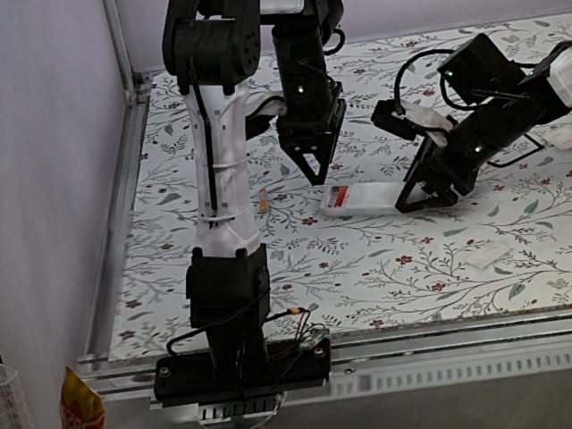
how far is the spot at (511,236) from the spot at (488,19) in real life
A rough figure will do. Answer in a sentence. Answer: The distance is about 0.6 m.
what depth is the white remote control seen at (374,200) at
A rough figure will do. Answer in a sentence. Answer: I'd estimate 2.8 m.
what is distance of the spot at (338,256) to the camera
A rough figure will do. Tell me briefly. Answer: 2.8 m or so.
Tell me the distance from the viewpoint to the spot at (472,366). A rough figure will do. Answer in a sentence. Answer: The camera is 2.5 m from the spot at (472,366).
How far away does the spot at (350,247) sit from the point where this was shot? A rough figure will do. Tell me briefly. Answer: Estimated at 2.8 m.
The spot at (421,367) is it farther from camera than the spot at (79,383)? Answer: Yes.
